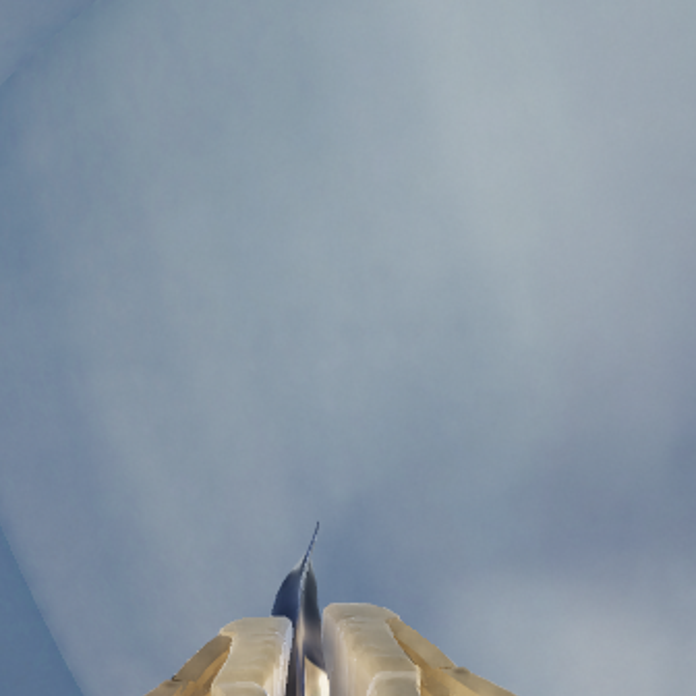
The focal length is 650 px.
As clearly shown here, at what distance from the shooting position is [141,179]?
0.180 meters

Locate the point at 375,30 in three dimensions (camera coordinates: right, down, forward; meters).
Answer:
(0.007, -0.067, 0.127)

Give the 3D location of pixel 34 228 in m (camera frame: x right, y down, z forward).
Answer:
(-0.117, -0.042, 0.221)

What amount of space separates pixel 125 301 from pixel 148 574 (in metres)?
0.123

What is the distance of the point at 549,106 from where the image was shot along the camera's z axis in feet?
0.377

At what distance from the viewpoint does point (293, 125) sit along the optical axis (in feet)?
0.481

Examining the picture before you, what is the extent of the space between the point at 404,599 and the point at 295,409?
6.4 centimetres

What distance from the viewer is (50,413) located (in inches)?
10.09

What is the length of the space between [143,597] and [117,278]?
0.148 meters

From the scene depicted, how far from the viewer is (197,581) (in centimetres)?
23.4

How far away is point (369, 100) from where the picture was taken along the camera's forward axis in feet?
0.440

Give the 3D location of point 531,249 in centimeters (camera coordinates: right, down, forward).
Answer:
(3.7, -1.9, 12.7)

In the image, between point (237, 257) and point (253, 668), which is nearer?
point (253, 668)

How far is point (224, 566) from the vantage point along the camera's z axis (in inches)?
8.69

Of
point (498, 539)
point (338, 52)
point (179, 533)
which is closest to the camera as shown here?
point (338, 52)

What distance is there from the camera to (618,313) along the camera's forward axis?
0.400 ft

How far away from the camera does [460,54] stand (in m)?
0.120

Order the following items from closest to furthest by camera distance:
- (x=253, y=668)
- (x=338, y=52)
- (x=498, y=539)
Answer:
1. (x=253, y=668)
2. (x=338, y=52)
3. (x=498, y=539)

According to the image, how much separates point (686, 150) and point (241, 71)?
0.105m

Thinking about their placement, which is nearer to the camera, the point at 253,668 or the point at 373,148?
the point at 253,668

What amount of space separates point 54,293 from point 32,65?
0.278 ft

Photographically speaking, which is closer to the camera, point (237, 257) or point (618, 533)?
point (618, 533)
